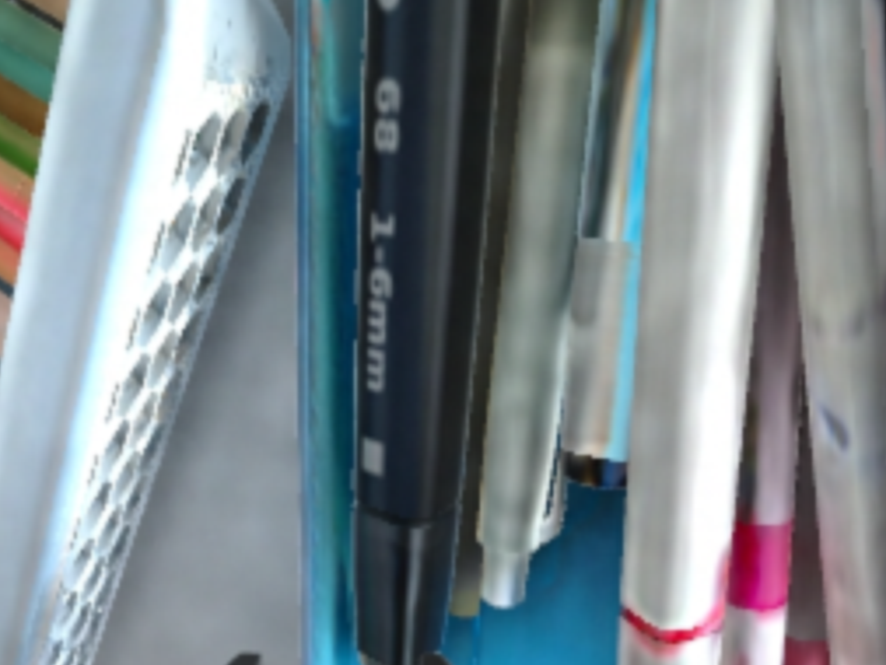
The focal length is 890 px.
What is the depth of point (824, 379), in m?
0.110
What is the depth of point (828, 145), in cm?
9.8
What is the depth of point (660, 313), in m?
0.112
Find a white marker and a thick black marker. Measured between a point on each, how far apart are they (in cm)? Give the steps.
White marker: pixel (702, 218), depth: about 10.5 cm
Thick black marker: pixel (439, 110), depth: about 11.8 cm
Difference across the image: about 3.5 cm
Depth difference = 11.8 - 10.5 = 1.3 cm
Straight-line distance = sqrt(difference across the image^2 + depth difference^2) = sqrt(3.5^2 + 1.3^2) = 3.7 cm
